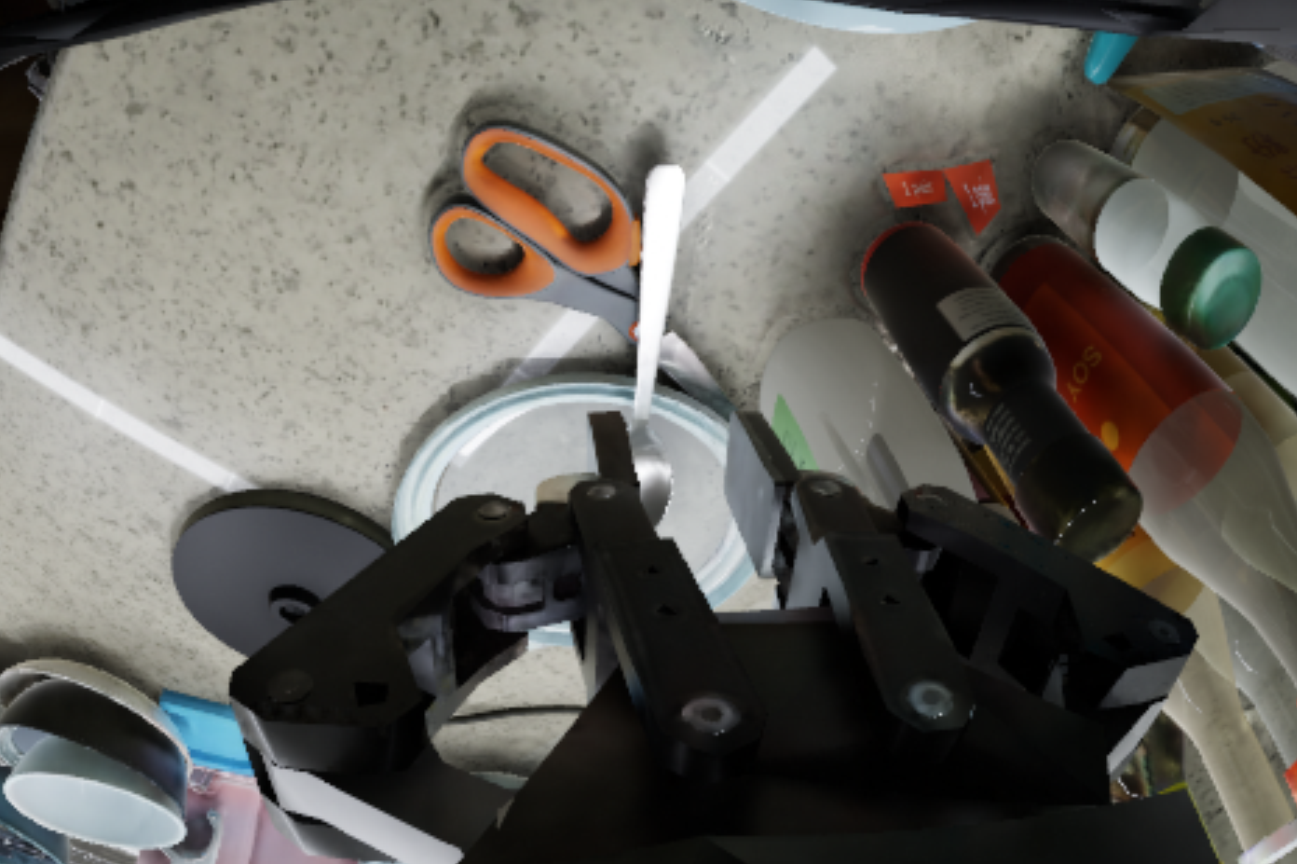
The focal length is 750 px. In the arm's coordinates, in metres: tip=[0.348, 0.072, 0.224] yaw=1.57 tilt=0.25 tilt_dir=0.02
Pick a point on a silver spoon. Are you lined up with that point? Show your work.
Silver spoon: at (649, 468)
Where the gripper would land: (620, 231)
Error right in the image ≈ 0.023 m
Error up in the image ≈ -0.125 m
Image right, in the arm's axes = (cos(yaw), sin(yaw)) = (cos(1.57), sin(1.57)) = (0.001, 1.000)
Image up, in the arm's axes = (-sin(yaw), cos(yaw)) = (-1.000, 0.001)
Move = error right × image right + error up × image up = 0.023 × (0.001, 1.000) + (-0.125) × (-1.000, 0.001) = (0.125, 0.023) m
Target = tip + move = (0.348, 0.072) + (0.125, 0.023) = (0.473, 0.095) m
Distance to move = √(0.125² + 0.023²) = 0.127 m
Lined up (within 0.02 m)? 0.127 ≥ 0.02, so no
